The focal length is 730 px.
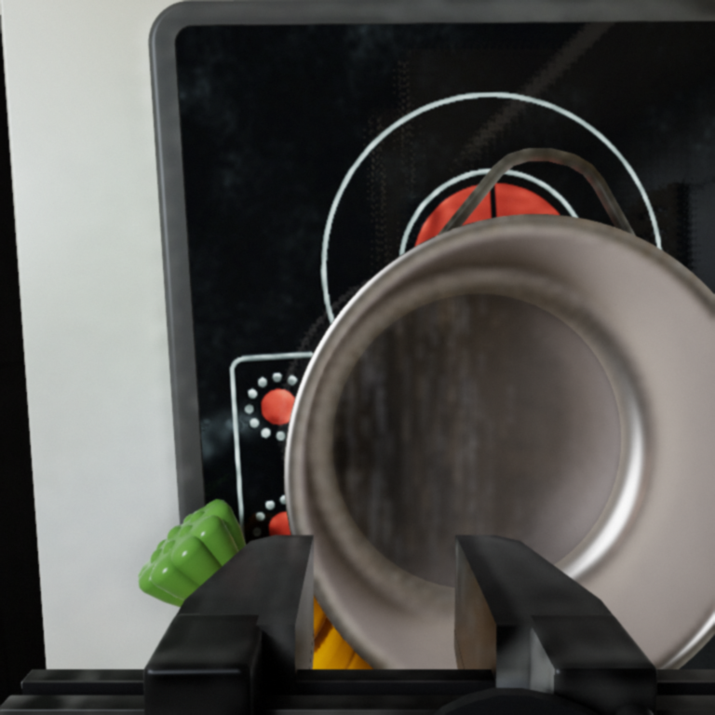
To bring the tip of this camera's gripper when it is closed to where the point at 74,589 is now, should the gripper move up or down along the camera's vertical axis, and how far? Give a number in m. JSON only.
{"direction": "down", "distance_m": 0.026}

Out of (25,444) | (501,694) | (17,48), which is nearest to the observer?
(501,694)

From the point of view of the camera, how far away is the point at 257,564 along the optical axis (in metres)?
0.118

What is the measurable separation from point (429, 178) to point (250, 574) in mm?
146

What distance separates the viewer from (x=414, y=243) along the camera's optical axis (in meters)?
0.222

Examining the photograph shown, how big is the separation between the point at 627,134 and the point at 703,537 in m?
0.124

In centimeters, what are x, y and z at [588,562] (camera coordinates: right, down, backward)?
(7.2, 6.4, -22.6)

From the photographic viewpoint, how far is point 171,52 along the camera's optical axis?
213mm

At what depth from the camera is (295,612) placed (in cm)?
9.9

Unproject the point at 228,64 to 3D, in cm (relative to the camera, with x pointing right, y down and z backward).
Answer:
(-3.8, -8.7, -21.5)

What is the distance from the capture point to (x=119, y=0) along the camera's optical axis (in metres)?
0.215

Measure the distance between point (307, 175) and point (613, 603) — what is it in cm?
15.3

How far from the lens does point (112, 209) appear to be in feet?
0.708

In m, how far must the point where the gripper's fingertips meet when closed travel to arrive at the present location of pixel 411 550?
0.086

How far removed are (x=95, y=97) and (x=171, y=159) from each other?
3.0cm

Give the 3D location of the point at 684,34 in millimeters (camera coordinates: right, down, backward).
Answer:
(104, -103, -231)

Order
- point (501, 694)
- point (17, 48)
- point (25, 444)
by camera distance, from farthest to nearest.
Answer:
point (25, 444) → point (17, 48) → point (501, 694)

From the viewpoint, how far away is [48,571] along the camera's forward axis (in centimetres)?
21.6

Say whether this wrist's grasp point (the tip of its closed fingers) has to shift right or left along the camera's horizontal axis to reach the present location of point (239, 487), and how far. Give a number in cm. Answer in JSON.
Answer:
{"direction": "left", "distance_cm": 4.0}

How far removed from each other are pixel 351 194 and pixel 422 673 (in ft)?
0.502

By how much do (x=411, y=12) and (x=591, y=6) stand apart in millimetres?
57

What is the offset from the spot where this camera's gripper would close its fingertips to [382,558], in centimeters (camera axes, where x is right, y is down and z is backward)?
(0.2, 1.8, -8.2)

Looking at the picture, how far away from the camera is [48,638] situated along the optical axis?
8.51 inches

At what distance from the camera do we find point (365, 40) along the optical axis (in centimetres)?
21.9

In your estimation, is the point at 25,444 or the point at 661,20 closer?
the point at 661,20

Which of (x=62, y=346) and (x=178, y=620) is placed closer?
(x=178, y=620)
